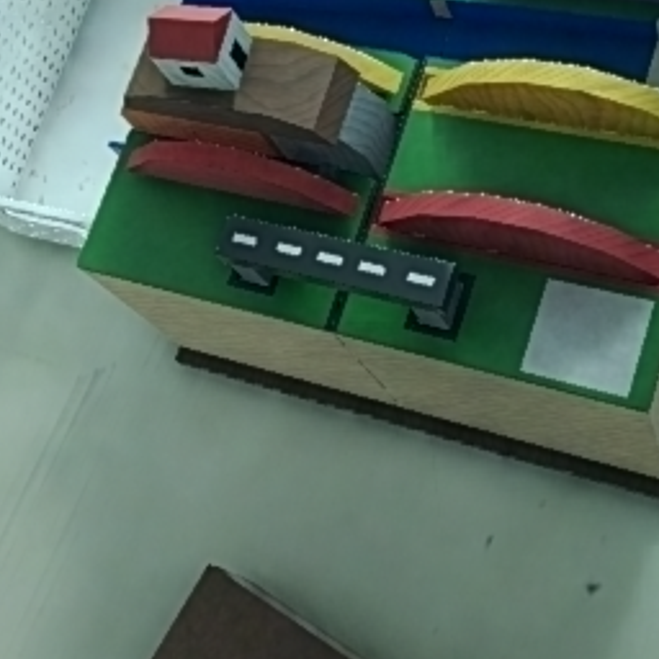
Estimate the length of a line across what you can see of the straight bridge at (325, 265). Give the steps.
Actual span ~ 10.0 cm
Opposite edges: (219, 240), (458, 298)
Span in pixels = sqrt((458 - 219)**2 + (298 - 240)**2) = 246 px
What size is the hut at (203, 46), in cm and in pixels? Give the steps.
Actual span ~ 4.2 cm
Opposite edges: (149, 43), (249, 50)
Span in pixels = sqrt((249 - 149)**2 + (50 - 43)**2) = 100 px
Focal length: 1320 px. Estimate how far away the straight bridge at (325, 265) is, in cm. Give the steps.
Distance = focal length * actual span / span in pixels = 1320 * 10.0 / 246 = 53.7 cm
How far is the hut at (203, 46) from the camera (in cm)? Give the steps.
Distance = focal length * actual span / span in pixels = 1320 * 4.2 / 100 = 55.4 cm
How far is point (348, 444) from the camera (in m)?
0.651
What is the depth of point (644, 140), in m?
0.512
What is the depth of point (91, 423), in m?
0.710
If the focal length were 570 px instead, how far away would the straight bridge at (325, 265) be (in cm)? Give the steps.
Distance = focal length * actual span / span in pixels = 570 * 10.0 / 246 = 23.2 cm
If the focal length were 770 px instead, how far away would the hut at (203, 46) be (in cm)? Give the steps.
Distance = focal length * actual span / span in pixels = 770 * 4.2 / 100 = 32.3 cm
